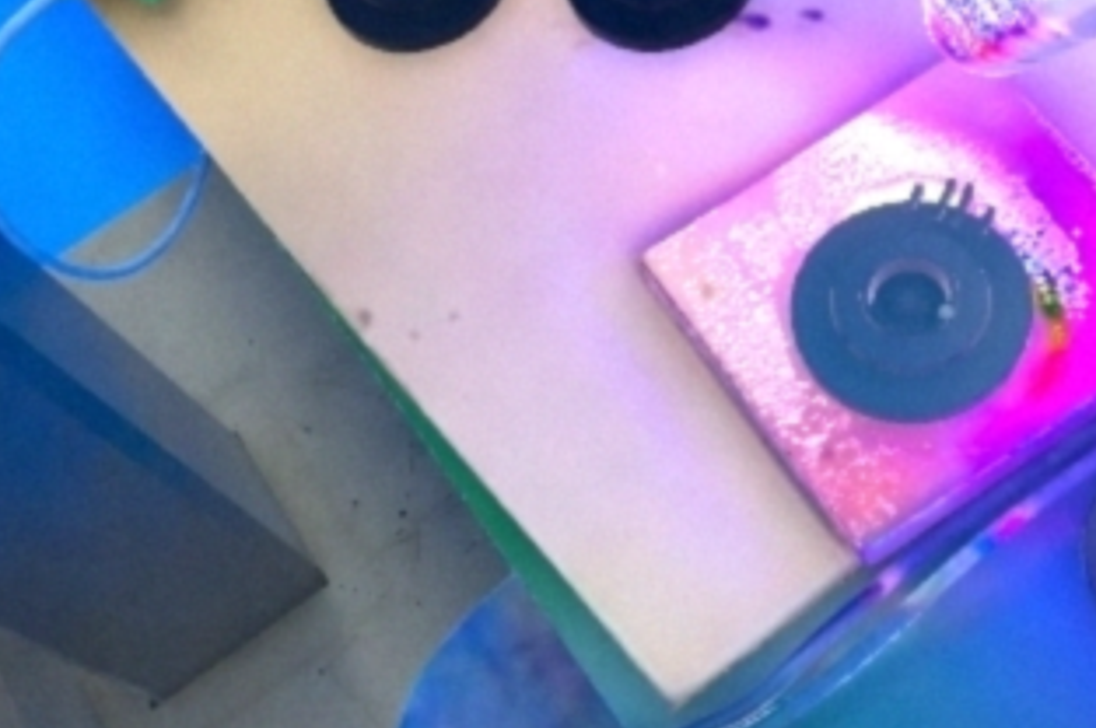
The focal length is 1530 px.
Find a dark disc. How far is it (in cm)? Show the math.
Pixel: (901, 334)
Opposite edges: (805, 364), (1018, 258)
Span in the image = √((1018 - 805)² + (364 - 258)²) = 238 px
True span ≈ 5.4 cm
Depth = focal length · true span / span in the image = 1530 · 5.4 / 238 = 34.7 cm
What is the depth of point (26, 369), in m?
0.60
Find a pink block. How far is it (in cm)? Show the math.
Pixel: (943, 120)
Opposite edges: (829, 137), (1043, 450)
Span in the image = √((1043 - 829)² + (450 - 137)²) = 379 px
True span ≈ 9.3 cm
Depth = focal length · true span / span in the image = 1530 · 9.3 / 379 = 37.5 cm
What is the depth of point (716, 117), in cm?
39.7
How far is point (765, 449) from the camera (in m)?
0.36
